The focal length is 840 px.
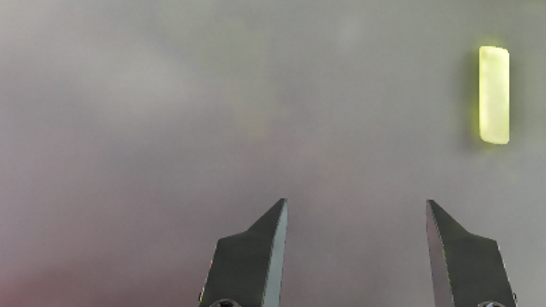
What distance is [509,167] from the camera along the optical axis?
259mm

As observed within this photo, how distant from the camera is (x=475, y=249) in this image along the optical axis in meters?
0.173

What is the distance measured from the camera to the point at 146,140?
26.4 centimetres

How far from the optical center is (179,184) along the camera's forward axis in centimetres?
26.7

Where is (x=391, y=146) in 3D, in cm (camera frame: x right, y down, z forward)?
(3.7, -0.2, 26.0)

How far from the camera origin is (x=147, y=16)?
0.256 metres

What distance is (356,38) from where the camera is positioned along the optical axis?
254mm

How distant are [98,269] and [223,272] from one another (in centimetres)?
11.4

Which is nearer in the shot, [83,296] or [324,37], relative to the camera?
[324,37]

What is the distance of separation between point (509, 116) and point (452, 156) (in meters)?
0.022

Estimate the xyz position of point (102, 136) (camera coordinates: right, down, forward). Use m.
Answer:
(-0.052, -0.005, 0.265)

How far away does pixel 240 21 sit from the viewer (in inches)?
10.04

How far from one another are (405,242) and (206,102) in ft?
0.253

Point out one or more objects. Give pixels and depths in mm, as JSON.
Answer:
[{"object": "green vegetable scrap", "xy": [499, 106], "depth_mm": 247}]

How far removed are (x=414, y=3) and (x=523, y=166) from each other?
62 mm

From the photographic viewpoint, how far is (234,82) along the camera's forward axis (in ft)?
0.849
